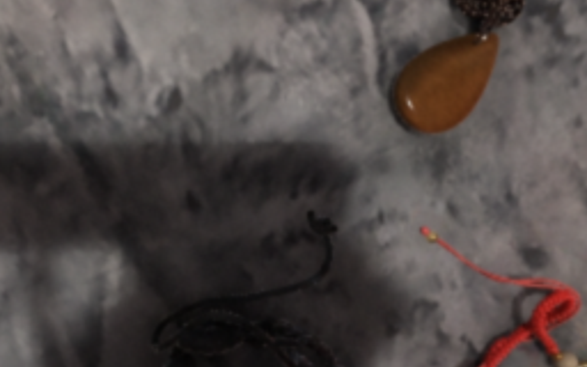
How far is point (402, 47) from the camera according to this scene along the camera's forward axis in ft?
0.574

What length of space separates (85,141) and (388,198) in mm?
102

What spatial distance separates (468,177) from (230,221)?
0.271 feet

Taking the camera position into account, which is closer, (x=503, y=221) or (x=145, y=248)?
(x=145, y=248)

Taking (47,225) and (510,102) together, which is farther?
(510,102)

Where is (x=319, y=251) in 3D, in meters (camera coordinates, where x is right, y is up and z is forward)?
(0.008, -0.023, 0.169)

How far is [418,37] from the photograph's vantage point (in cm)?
17.6

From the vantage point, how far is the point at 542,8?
18.4cm

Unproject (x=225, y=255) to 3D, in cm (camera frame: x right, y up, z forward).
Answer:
(-2.3, -2.5, 16.3)

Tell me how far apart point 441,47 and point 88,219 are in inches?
4.94

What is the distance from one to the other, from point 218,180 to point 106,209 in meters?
0.038

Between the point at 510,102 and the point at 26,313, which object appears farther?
the point at 510,102

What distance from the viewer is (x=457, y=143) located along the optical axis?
18.0 cm

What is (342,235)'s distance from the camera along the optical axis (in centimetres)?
17.0

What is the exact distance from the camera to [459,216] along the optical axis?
18.0 centimetres

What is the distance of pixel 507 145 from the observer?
7.24 inches

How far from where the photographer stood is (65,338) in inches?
6.06
